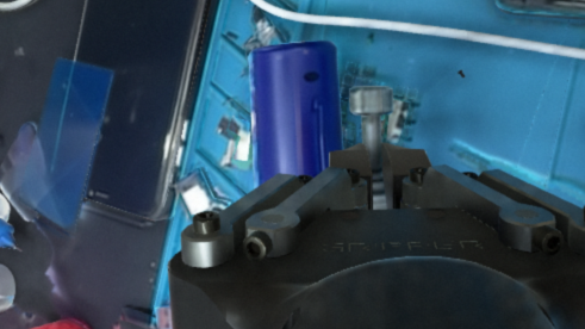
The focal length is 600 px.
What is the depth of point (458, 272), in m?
0.088
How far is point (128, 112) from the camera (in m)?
0.319
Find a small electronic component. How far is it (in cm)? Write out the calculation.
Location: (243, 147)
Opposite edges: (236, 159), (241, 119)
Size in the image = √((241 - 236)² + (159 - 119)²) = 40 px
Physical size ≈ 2.0 cm
Distance = focal length · physical size / size in the image = 600 · 2.0 / 40 = 30.0 cm
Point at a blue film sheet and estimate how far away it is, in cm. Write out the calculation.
Location: (80, 106)
Opposite edges: (46, 216), (84, 63)
Size in the image = √((84 - 46)² + (216 - 63)²) = 158 px
Physical size ≈ 8.7 cm
Distance = focal length · physical size / size in the image = 600 · 8.7 / 158 = 33.0 cm
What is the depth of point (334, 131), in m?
0.258
